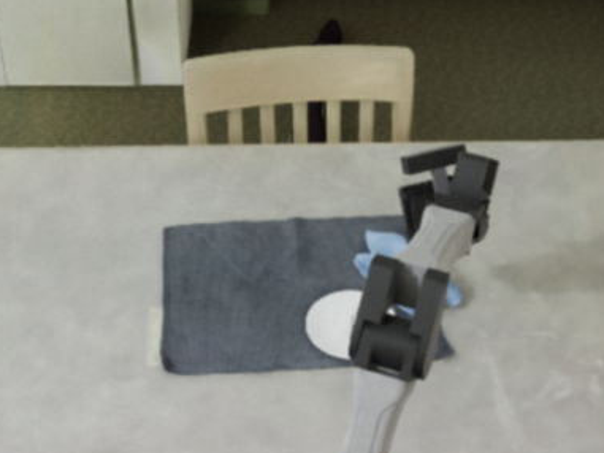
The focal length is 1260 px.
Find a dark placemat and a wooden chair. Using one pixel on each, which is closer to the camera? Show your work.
Dark placemat: pixel (262, 295), depth ≈ 196.2 cm
Wooden chair: pixel (210, 84), depth ≈ 225.4 cm
Compare the depths: 196.2 < 225.4
Closer: dark placemat
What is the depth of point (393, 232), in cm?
208.4
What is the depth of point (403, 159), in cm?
175.1
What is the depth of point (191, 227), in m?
2.077
